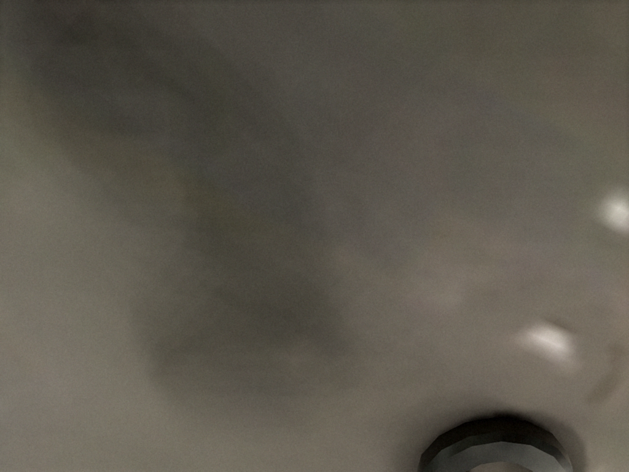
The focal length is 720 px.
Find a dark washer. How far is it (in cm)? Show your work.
Location: (500, 444)
Edges: (431, 444), (560, 444)
Span in pixels = 560 - 431 = 129 px
Physical span: about 1.9 cm
Depth = focal length * physical span / span in pixels = 720 * 1.9 / 129 = 10.6 cm
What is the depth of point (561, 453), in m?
0.107
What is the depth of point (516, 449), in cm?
10.6
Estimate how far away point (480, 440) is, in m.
0.106
